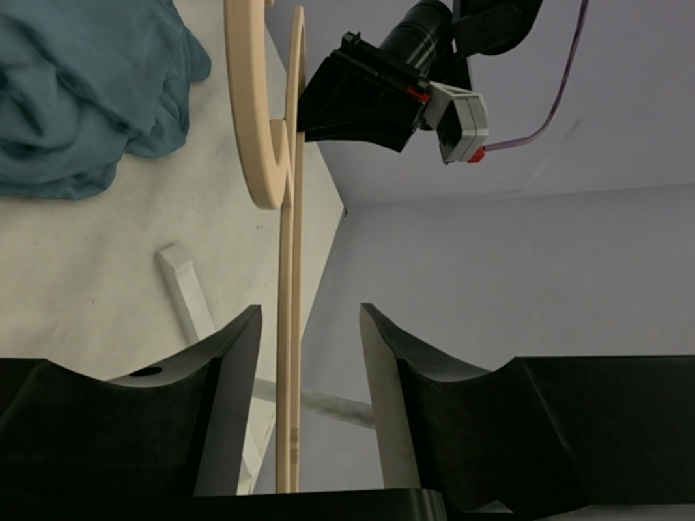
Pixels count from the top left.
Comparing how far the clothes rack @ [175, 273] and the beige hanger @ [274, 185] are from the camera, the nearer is the beige hanger.
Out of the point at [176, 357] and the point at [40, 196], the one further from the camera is the point at [40, 196].
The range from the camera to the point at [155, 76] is 26.5 cm.
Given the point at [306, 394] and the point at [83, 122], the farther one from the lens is the point at [306, 394].
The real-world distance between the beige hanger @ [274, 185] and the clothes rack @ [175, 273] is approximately 32.5 cm.
